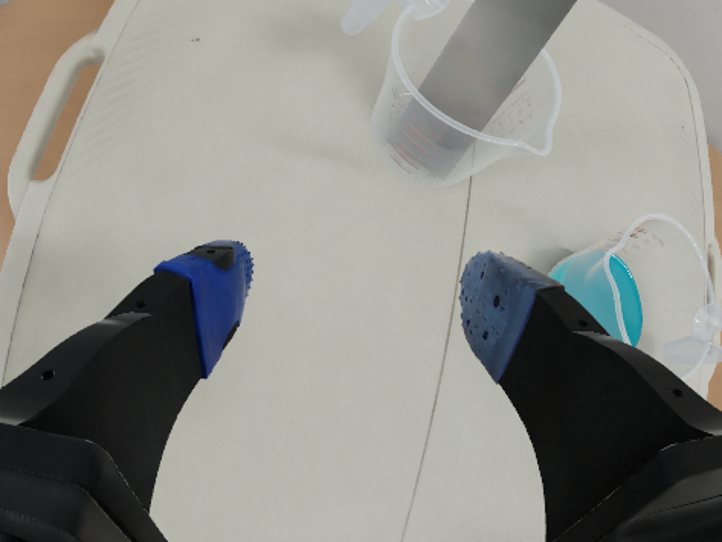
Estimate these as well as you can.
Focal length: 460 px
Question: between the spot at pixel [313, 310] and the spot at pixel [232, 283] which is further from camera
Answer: spot at pixel [313, 310]

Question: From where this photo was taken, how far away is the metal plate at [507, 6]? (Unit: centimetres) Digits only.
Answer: 21.0

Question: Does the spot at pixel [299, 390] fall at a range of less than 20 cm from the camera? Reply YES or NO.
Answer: NO

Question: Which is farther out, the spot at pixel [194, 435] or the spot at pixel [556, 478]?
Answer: spot at pixel [194, 435]

